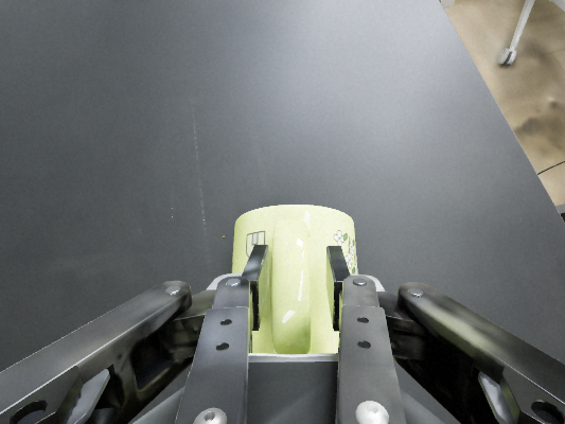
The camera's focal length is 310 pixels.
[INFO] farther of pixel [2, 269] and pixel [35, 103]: pixel [35, 103]
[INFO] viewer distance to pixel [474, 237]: 25.5 centimeters
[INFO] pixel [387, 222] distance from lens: 26.3 centimeters
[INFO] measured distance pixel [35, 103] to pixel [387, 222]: 35.7 centimeters
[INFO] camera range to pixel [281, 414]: 6.2 centimeters
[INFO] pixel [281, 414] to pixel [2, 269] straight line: 30.7 centimeters
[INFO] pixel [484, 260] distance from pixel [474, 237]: 2.0 centimeters
